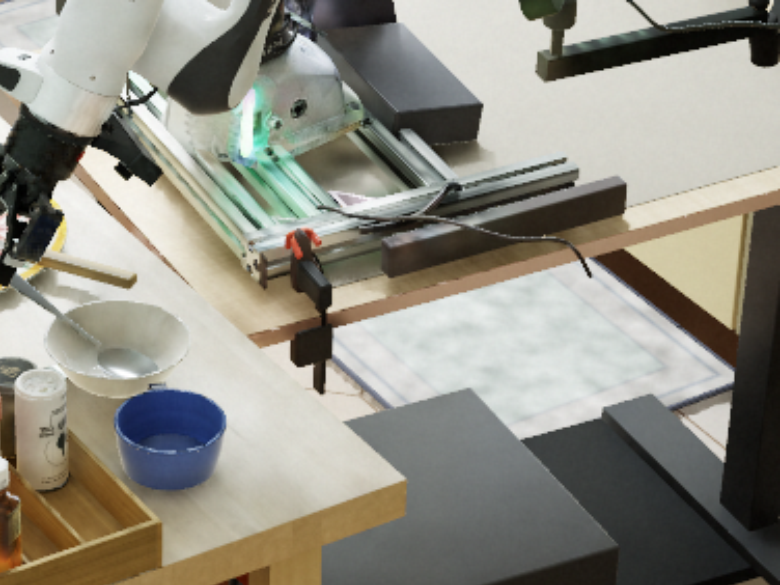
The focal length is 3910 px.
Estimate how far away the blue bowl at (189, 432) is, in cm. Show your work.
Actual size ~ 10.2 cm
Edges: (116, 435), (223, 435)
Size in the image = 223 - 116 = 107 px
Distance = focal length * actual size / size in the image = 3910 * 10.2 / 107 = 372.7 cm
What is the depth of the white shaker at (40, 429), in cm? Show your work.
Actual size ~ 12.0 cm
Edges: (38, 369), (44, 493)
Size in the image = sqrt((44 - 38)**2 + (493 - 369)**2) = 124 px
Distance = focal length * actual size / size in the image = 3910 * 12.0 / 124 = 378.4 cm
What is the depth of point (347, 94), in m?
4.348
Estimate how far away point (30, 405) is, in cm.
365.1
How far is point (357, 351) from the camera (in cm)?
555.7
